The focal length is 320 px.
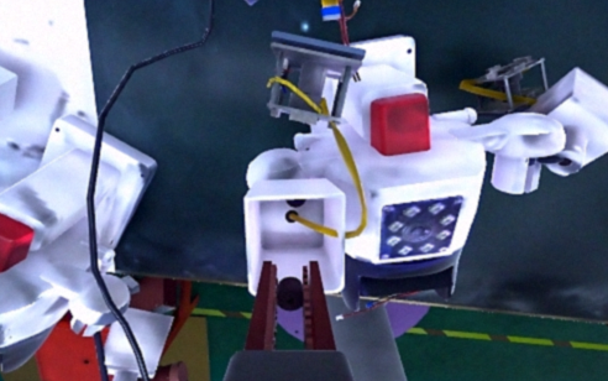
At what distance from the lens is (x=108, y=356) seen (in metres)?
0.281

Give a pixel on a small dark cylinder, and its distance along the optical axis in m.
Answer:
(288, 295), 0.139 m

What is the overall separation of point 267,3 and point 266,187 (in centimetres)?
21.3

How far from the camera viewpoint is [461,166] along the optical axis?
0.610ft

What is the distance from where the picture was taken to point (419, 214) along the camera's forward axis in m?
0.193

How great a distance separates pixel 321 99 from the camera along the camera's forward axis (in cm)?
17.0

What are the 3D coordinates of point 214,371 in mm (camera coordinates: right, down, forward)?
(-479, 961, 1684)

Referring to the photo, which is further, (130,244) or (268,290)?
(130,244)

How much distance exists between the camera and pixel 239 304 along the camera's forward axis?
58.31 inches

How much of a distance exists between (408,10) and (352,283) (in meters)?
0.258

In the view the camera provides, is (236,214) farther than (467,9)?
Yes

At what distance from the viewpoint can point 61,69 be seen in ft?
1.035

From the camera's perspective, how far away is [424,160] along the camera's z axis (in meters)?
0.192

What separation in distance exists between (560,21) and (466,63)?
0.090 meters

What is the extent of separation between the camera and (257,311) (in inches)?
4.66

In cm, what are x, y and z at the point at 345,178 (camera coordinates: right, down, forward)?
(2.5, -0.7, 19.6)

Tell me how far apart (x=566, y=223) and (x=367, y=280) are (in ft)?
1.092

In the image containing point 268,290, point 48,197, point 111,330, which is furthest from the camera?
point 111,330
